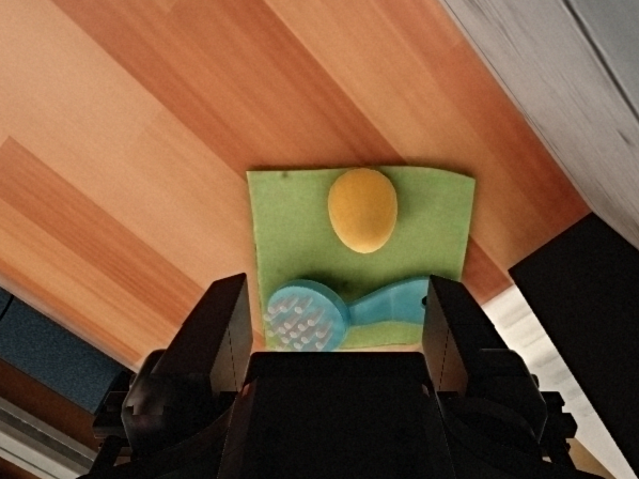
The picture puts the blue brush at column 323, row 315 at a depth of 23.3 cm.
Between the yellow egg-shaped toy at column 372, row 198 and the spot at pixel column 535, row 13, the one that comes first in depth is the spot at pixel column 535, row 13.
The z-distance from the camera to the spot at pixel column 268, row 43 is 20.2 cm.
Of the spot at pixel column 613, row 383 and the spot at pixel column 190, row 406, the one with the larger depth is the spot at pixel column 613, row 383.
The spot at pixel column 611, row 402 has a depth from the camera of 16.1 cm.
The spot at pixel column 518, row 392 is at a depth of 9.1 cm.
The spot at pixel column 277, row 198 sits 22.9 cm from the camera.
